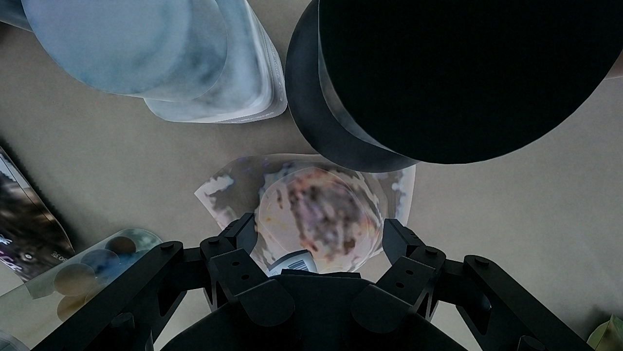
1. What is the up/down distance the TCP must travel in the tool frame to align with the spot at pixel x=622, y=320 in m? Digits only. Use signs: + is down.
+0.103
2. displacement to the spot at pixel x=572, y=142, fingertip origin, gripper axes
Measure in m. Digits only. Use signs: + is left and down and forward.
(-0.186, -0.057, +0.026)
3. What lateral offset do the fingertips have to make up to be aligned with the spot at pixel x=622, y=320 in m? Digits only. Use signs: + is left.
-0.276
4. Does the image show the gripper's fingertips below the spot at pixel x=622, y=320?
no
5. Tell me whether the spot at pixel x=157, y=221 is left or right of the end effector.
left
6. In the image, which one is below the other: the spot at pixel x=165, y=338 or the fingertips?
the spot at pixel x=165, y=338
